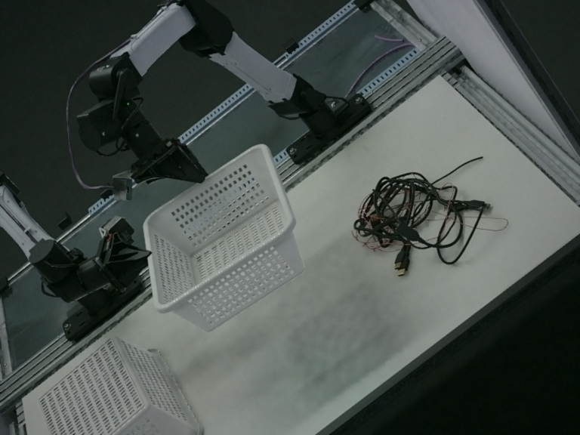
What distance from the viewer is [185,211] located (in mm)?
2479

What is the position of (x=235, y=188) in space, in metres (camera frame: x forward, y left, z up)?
(2.470, 0.100, 0.053)

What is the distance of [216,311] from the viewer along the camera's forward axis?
2291 mm

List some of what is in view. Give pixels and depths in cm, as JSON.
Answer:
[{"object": "long black data cable", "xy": [478, 206], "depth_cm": 234.5}, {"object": "white plastic basket", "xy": [168, 224], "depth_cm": 248.4}]

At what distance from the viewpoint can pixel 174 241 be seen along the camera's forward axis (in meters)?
2.486

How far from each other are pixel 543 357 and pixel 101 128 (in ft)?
4.214

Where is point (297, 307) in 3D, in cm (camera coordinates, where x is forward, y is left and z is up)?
(247.6, -1.3, -16.5)

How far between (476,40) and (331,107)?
54.4 cm

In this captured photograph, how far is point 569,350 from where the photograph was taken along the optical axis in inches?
122.59

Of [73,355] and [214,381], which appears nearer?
[214,381]

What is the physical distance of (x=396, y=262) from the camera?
2.367 metres

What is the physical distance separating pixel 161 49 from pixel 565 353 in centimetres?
123.1

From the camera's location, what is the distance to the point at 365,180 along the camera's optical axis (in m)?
2.646

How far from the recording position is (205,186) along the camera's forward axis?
2469mm

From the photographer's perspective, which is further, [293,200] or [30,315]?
[30,315]

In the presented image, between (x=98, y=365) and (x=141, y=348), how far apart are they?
0.112m

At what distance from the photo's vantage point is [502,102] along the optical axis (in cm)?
262.8

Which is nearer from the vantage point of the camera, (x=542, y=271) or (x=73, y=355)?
(x=542, y=271)
